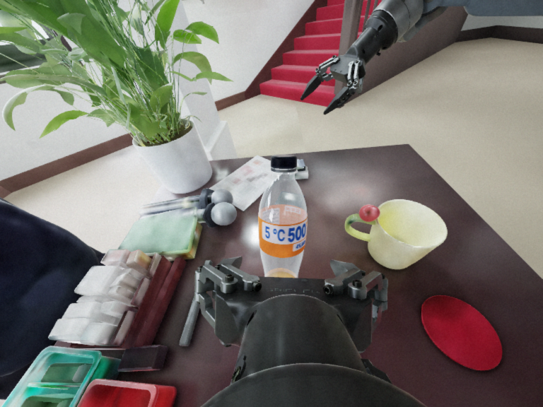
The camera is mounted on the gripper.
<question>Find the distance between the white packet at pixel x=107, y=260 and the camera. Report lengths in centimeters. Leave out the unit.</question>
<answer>32.5</answer>
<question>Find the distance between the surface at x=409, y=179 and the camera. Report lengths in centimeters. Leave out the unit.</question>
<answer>47.5</answer>
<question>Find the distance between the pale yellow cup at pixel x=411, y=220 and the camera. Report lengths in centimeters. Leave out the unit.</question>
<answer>32.7</answer>
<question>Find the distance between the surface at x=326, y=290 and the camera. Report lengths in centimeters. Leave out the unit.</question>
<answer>11.0</answer>
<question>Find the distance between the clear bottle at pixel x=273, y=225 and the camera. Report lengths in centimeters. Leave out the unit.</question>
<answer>21.1</answer>
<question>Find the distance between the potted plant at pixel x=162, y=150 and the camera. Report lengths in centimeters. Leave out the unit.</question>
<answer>43.9</answer>
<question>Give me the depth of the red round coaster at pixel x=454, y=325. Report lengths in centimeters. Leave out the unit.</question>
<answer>26.2</answer>
